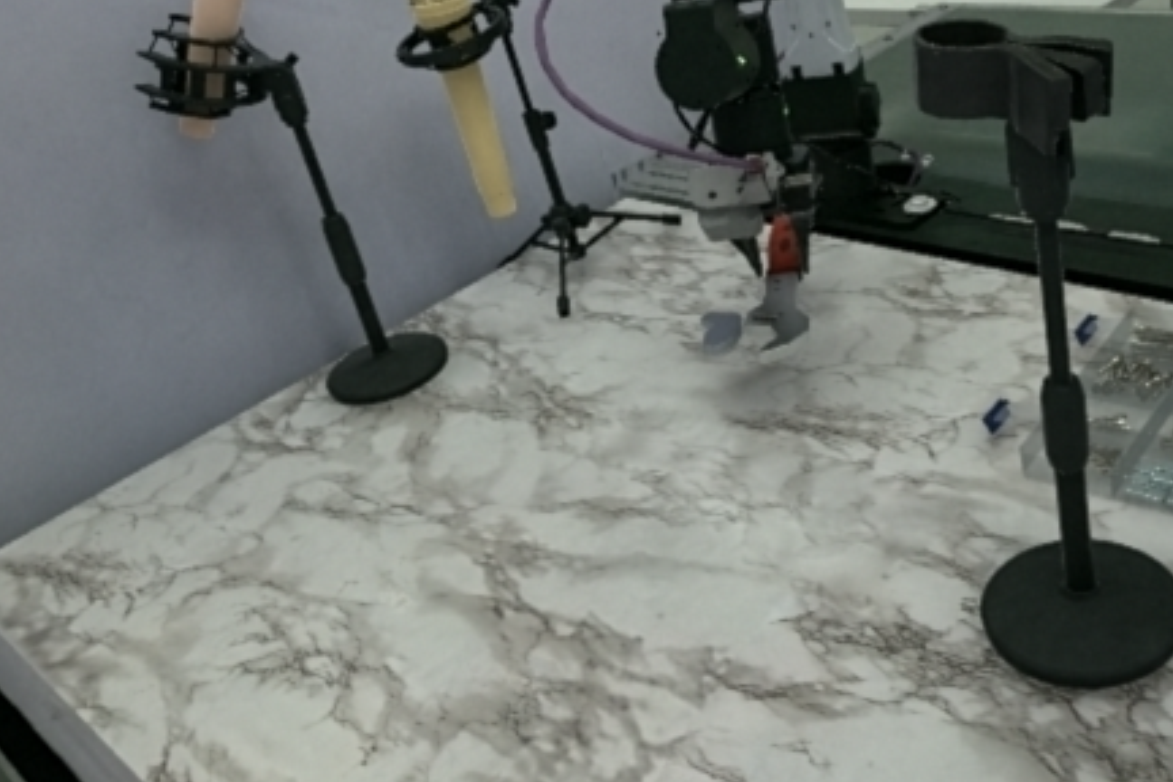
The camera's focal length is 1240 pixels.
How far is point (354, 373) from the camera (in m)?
1.088
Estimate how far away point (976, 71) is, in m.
0.545
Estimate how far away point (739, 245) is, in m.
0.950
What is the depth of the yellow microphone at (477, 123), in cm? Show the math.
Actual size ≈ 14.1 cm
Opposite edges: (459, 68), (507, 215)
Size in the image = √((507 − 459)² + (215 − 68)²) = 155 px
Distance = focal length × actual size / size in the image = 1240 × 14.1 / 155 = 112.8 cm
